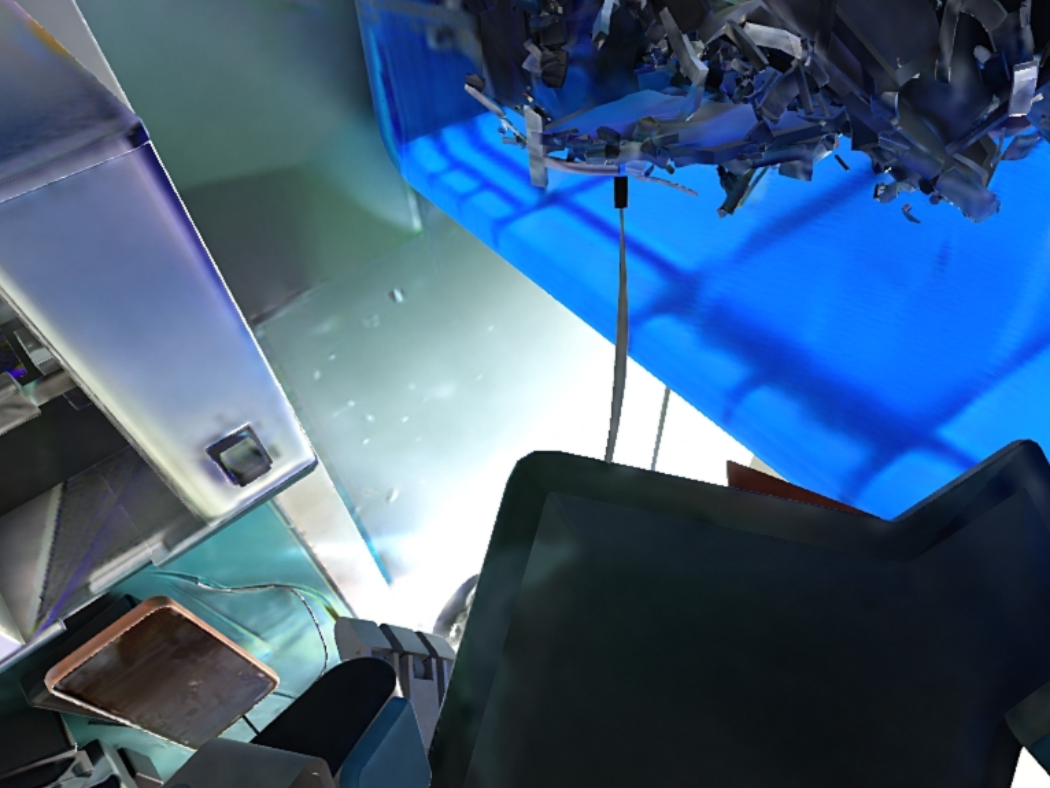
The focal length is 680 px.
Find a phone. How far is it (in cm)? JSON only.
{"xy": [115, 670], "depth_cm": 40.9}
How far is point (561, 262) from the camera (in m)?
0.301
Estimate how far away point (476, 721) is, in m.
0.129
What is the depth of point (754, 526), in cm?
13.5
